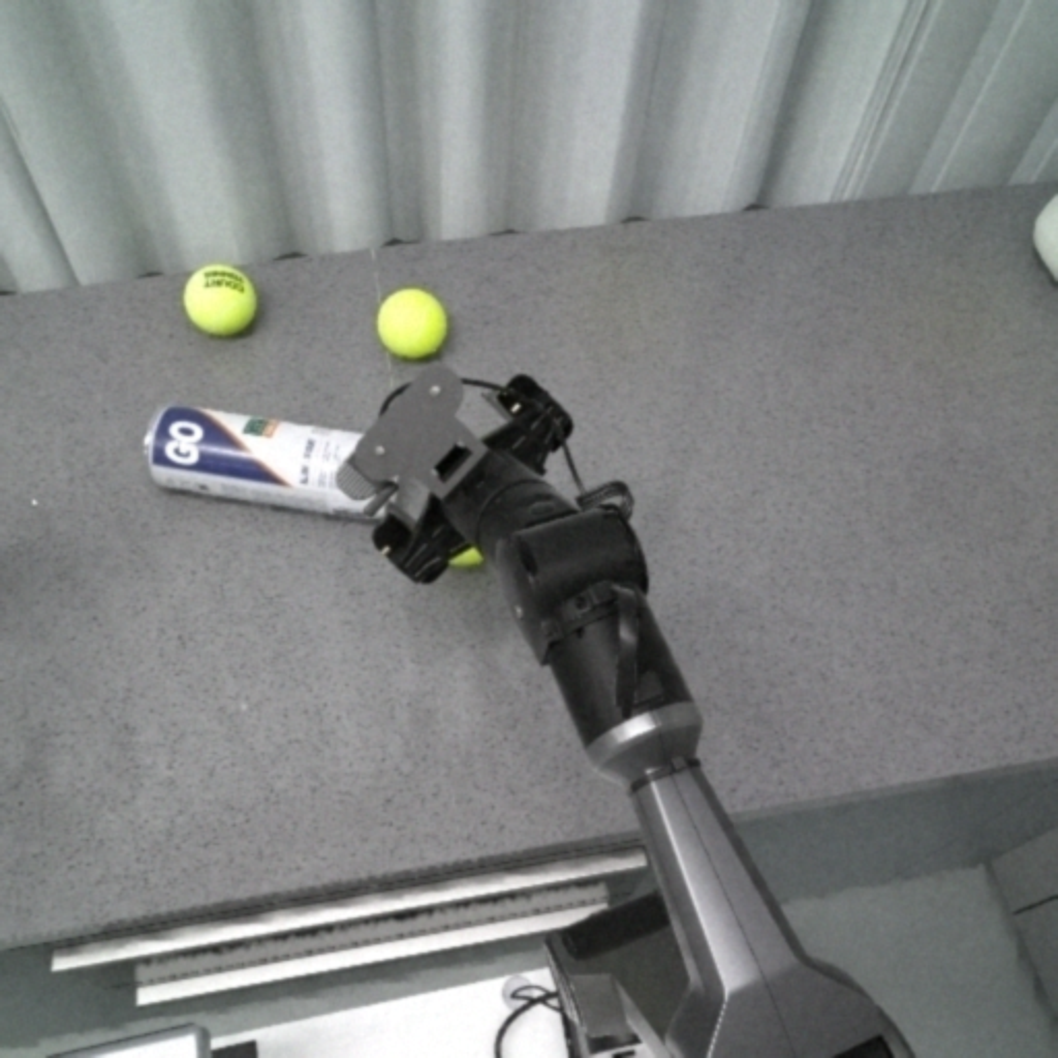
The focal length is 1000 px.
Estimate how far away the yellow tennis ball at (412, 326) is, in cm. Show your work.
Real size ≈ 6.6 cm
Edge pixels: (412, 289), (412, 359)
Apparent size = 359 - 289 = 70 px
Distance from the camera = focal length * real size / apparent size = 1000 * 6.6 / 70 = 94.3 cm
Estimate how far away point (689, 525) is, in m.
0.928
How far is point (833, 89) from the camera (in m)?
1.046
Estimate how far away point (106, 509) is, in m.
0.901
